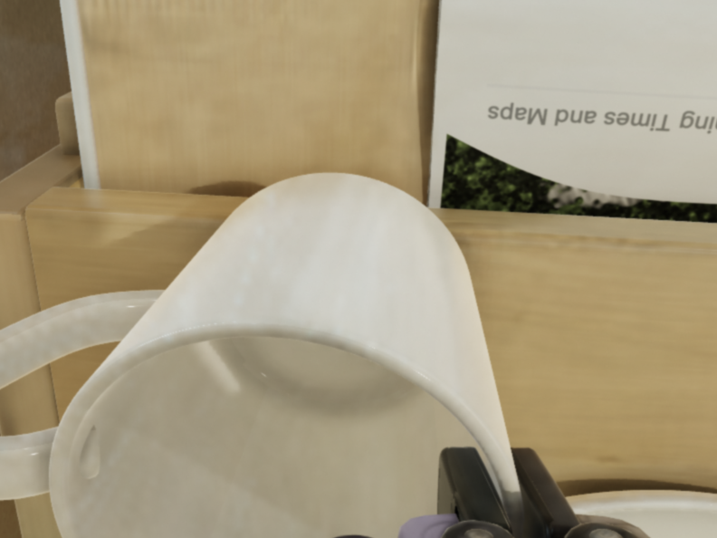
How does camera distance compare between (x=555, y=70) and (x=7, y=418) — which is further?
(x=7, y=418)

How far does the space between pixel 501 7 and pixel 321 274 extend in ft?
0.406

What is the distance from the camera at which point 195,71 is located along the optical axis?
255mm

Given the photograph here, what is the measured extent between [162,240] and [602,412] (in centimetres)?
15.3

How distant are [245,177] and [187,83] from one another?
37 mm

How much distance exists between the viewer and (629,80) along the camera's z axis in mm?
237

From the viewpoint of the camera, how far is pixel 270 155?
266mm

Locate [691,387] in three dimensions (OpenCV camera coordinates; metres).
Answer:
(0.106, 0.038, 0.247)

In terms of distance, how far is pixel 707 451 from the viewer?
25.7 centimetres

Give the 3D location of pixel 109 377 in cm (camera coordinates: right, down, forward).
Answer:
(-4.5, 1.9, 13.7)

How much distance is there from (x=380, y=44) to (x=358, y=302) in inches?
5.16

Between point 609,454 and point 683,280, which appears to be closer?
point 683,280

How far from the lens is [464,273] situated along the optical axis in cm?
20.4

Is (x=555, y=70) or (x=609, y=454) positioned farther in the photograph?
(x=609, y=454)

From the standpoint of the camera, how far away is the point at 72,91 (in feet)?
0.855

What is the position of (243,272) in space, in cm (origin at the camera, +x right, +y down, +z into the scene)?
(-2.3, 0.1, 15.1)

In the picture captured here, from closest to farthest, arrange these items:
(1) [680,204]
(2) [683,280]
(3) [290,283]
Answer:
(3) [290,283] → (2) [683,280] → (1) [680,204]

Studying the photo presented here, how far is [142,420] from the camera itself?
18.7 centimetres

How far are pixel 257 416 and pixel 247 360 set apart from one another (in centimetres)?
1.8

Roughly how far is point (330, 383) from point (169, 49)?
0.399ft

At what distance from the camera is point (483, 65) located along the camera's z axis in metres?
0.239

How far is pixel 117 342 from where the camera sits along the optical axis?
25.8 centimetres

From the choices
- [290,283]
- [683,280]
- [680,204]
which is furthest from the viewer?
[680,204]
